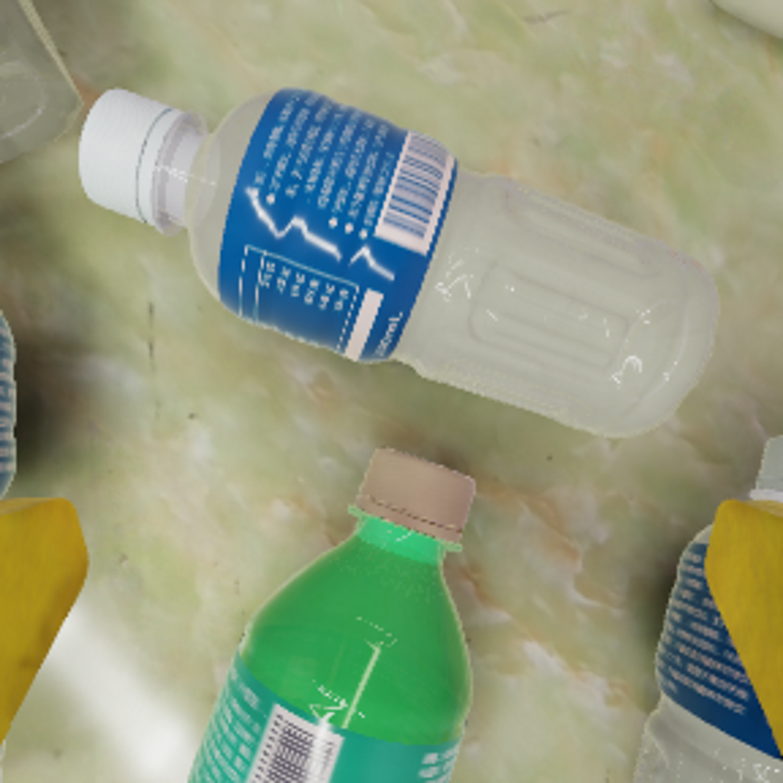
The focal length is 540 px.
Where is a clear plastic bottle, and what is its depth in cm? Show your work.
Location: (365, 275)
Endpoints: (158, 158), (703, 368)
Size in pixels = √((703 - 158)² + (368 - 158)²) = 584 px
True size ≈ 14.7 cm
Depth = focal length × true size / size in pixels = 540 × 14.7 / 584 = 13.6 cm
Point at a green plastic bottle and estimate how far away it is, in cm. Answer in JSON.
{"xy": [398, 672], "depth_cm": 11.7}
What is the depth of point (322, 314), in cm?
13.3
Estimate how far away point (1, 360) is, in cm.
13.5
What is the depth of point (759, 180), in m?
0.222
